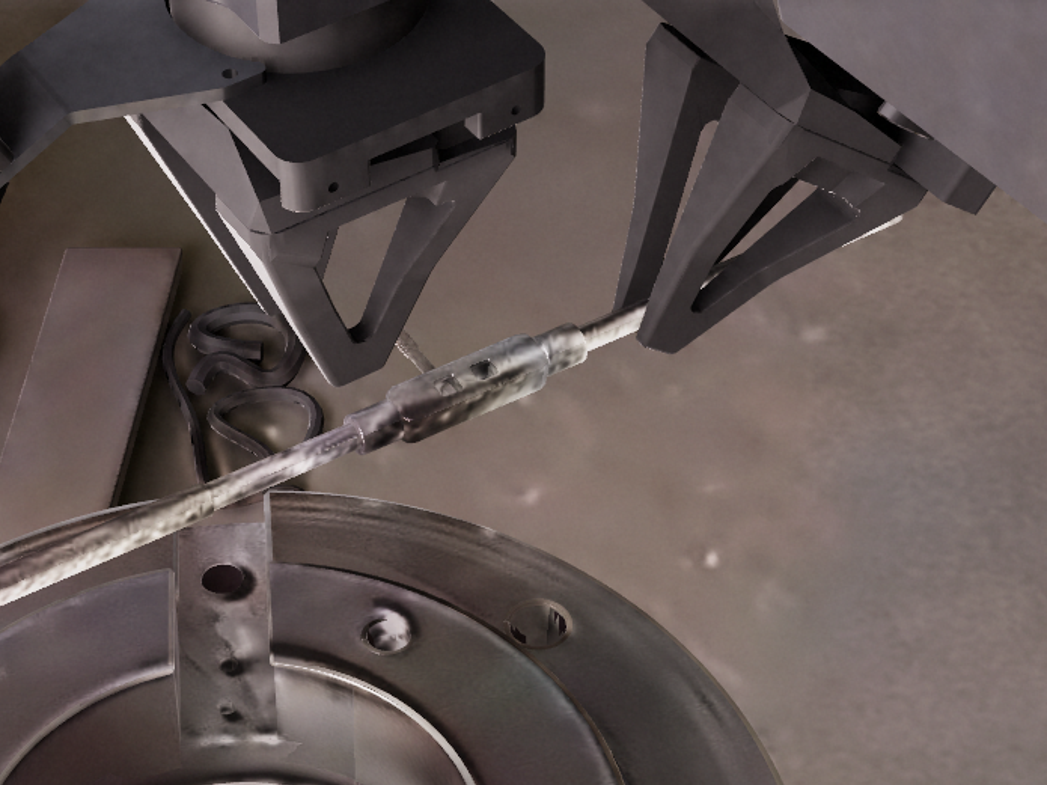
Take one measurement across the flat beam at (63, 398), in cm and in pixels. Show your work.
Real size ≈ 10.4 cm
Edges: (22, 385), (139, 422)
Size in pixels = √((139 - 22)² + (422 - 385)²) = 123 px
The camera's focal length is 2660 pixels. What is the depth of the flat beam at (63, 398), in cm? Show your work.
Depth = focal length × real size / size in pixels = 2660 × 10.4 / 123 = 224.9 cm
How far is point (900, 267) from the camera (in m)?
2.25
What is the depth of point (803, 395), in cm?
214.3
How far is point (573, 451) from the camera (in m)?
2.11
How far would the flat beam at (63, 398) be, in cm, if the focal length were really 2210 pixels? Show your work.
Depth = focal length × real size / size in pixels = 2210 × 10.4 / 123 = 186.9 cm
